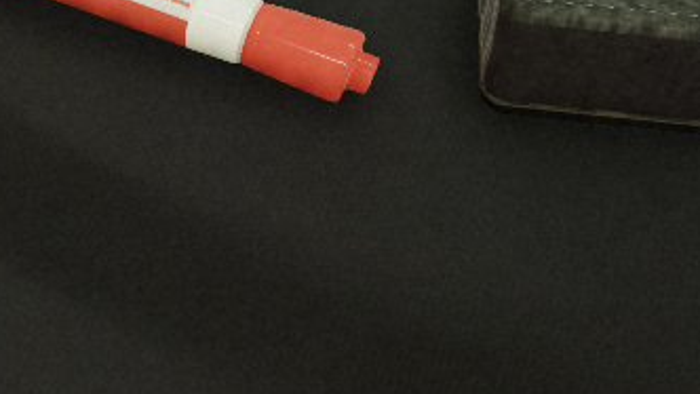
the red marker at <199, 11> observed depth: 7.5 inches
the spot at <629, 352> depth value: 6.9 inches
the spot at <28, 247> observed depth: 6.7 inches
